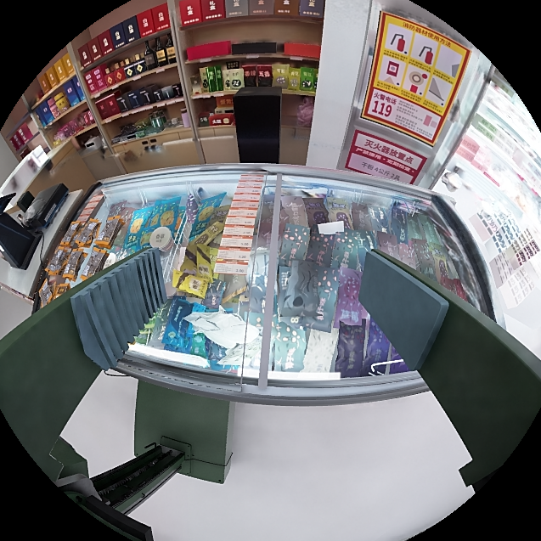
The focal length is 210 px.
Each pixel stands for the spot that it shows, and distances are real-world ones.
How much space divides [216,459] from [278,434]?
0.404m

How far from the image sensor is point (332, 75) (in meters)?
0.868

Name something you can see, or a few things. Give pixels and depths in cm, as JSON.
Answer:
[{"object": "black till terminal", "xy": [36, 239], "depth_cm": 56.8}, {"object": "snack packet", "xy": [86, 274], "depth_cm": 48.1}]

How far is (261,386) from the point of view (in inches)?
16.43

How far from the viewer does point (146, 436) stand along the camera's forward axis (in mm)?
702

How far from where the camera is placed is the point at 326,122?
1.201 m

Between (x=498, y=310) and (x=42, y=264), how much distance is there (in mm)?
1892

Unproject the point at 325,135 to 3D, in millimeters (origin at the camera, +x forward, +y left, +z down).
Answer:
(1296, -411, -1005)

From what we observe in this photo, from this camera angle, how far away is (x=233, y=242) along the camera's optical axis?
55.8cm

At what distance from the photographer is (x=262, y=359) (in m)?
0.441

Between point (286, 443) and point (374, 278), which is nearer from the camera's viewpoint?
point (374, 278)

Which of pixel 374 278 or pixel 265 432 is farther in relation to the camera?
pixel 265 432

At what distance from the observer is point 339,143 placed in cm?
130.5

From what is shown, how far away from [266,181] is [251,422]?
122.3 cm

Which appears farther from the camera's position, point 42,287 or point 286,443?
point 286,443

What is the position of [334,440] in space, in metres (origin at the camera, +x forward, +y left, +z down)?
(0.910, -0.377, 1.003)

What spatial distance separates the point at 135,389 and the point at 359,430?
1.445 m

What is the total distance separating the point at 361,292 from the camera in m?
0.084
